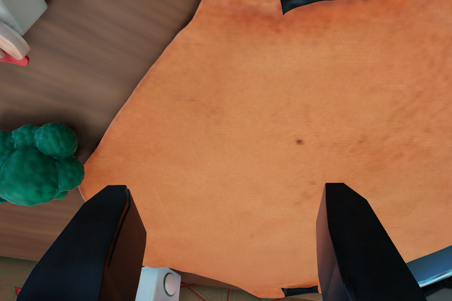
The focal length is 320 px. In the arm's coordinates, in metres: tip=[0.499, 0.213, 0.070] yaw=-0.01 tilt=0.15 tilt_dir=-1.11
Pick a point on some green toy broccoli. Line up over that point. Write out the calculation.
Green toy broccoli: at (48, 152)
Where the gripper would land: (231, 79)
Gap right in the picture ≈ -0.090 m
Gap up in the picture ≈ -0.027 m
Picture right, in the arm's axes = (cos(yaw), sin(yaw)) = (cos(-0.01), sin(-0.01)) = (1.000, -0.010)
Picture up, in the arm's axes = (-sin(yaw), cos(yaw)) = (0.010, 1.000)
Move = gap right × picture right + gap up × picture up = -0.090 × (1.000, -0.010) + (-0.027) × (0.010, 1.000) = (-0.090, -0.026) m
Goal = tip + move = (0.499, 0.213) + (-0.090, -0.026) = (0.409, 0.187) m
Distance to move = √((-0.090)² + (-0.026)²) = 0.094 m
Lined up before moving (within 0.02 m)? 0.094 ≥ 0.02, so no
